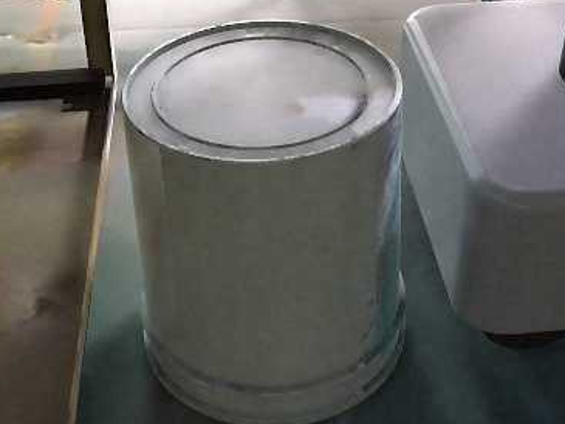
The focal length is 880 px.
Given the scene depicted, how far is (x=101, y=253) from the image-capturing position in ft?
4.101

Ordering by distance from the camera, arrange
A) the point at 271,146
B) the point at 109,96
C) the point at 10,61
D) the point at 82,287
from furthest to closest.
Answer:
the point at 10,61 > the point at 109,96 > the point at 82,287 > the point at 271,146

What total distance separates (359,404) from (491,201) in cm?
28.7

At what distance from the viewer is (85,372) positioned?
1.074 metres

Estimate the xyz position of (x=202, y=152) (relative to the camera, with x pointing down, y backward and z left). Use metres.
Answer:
(-0.056, -0.824, 0.076)

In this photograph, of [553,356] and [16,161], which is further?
[16,161]

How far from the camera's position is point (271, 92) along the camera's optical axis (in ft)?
2.972

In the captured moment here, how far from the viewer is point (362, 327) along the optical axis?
969 mm

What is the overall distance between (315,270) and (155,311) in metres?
0.222

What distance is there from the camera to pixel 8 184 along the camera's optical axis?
1197mm

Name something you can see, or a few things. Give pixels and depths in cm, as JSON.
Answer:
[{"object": "white bucket", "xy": [217, 194], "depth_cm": 82.3}]

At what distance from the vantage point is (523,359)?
1.066 metres

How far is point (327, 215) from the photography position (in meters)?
0.848

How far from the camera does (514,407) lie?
1.009 meters

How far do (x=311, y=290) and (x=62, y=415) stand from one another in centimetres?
28.3

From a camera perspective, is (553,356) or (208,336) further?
(553,356)

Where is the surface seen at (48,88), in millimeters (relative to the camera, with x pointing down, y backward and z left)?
(-191, -1364, 363)

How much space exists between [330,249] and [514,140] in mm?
270
